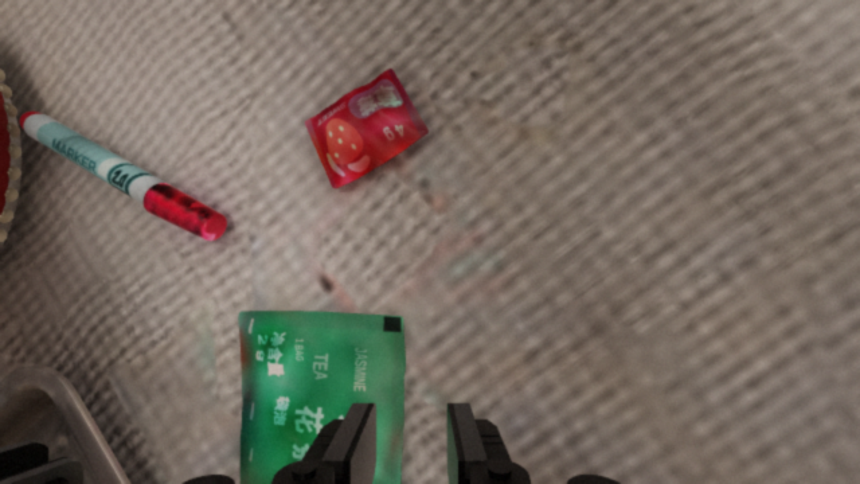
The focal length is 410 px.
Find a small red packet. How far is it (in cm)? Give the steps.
Pixel: (354, 128)
Endpoints: (318, 156), (411, 101)
Size in pixels = sqrt((411 - 318)**2 + (156 - 101)**2) = 108 px
Real size ~ 5.5 cm
Depth = focal length * real size / size in pixels = 410 * 5.5 / 108 = 20.9 cm
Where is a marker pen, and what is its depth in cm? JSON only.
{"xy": [133, 176], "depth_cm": 22.5}
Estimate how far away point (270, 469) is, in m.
0.21
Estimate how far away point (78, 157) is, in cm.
23.3
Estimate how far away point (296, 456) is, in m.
0.21
